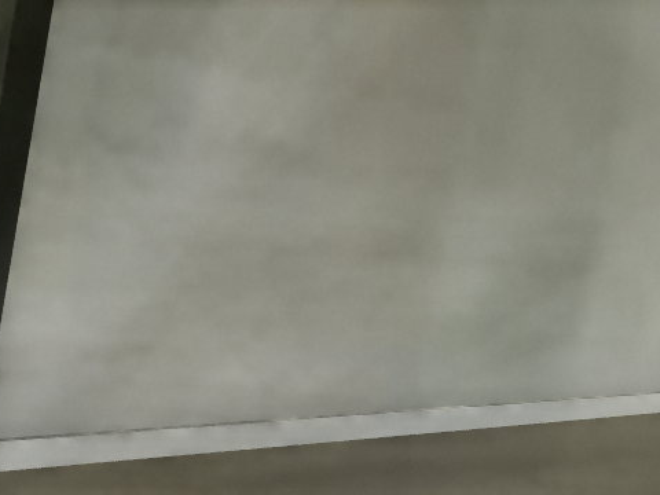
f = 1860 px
Measured from the camera, the point at (201,382) is 56.9cm away.
Along the camera's viewing axis, the point at (571,129) is 70.0cm out.
Of the point at (28,7) and the point at (444,94), the more distant from the viewpoint is the point at (444,94).
As the crow flies, the point at (201,382) to the point at (444,94) is 13.7cm.
In this photo, of the point at (0,433) and the point at (564,468), the one closer to the camera is the point at (0,433).
Measured in 3D, the distance from the point at (571,129) to the point at (0,433) is 28.0cm.
The point at (116,322) appears at a camera distance of 53.3cm.
